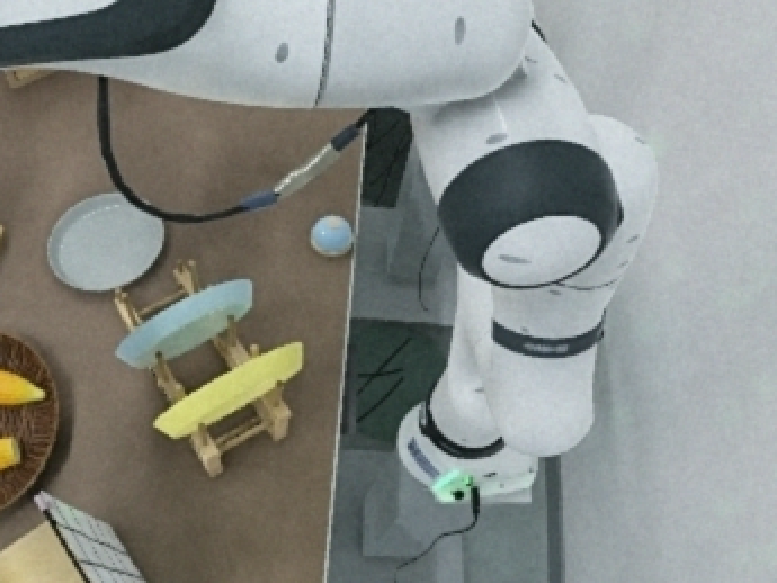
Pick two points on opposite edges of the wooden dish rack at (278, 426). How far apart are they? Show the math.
Actual size ≈ 11.7 cm
Edges: (198, 454), (286, 407)
Apparent size = sqrt((286 - 198)^2 + (454 - 407)^2) = 100 px
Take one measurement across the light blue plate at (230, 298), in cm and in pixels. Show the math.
Actual size ≈ 17.0 cm
Edges: (120, 357), (252, 292)
Apparent size = sqrt((252 - 120)^2 + (357 - 292)^2) = 147 px
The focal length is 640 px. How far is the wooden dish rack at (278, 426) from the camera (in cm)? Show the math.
Distance = focal length * actual size / apparent size = 640 * 11.7 / 100 = 74.9 cm
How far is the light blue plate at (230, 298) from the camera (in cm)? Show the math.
Distance = focal length * actual size / apparent size = 640 * 17.0 / 147 = 74.0 cm
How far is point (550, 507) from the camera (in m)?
1.60
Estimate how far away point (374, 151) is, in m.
2.08
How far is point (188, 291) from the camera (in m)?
0.88
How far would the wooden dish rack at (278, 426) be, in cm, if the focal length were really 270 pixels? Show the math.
Distance = focal length * actual size / apparent size = 270 * 11.7 / 100 = 31.6 cm
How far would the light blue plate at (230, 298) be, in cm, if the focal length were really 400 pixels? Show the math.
Distance = focal length * actual size / apparent size = 400 * 17.0 / 147 = 46.3 cm
